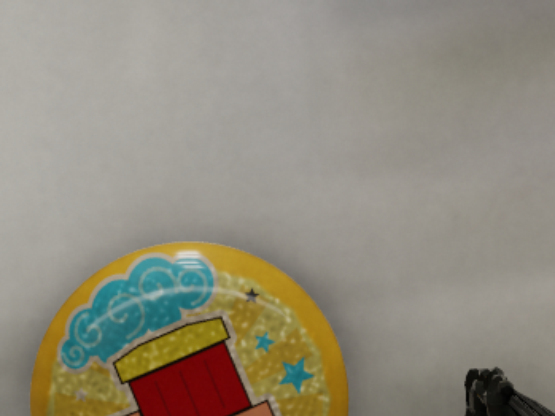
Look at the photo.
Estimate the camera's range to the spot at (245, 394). about 0.098 m
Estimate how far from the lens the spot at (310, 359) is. about 0.099 m
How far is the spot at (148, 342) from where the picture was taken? about 0.097 m
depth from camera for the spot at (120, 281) about 0.098 m
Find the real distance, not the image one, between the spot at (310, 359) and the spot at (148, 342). about 0.021 m
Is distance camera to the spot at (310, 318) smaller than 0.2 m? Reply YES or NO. YES
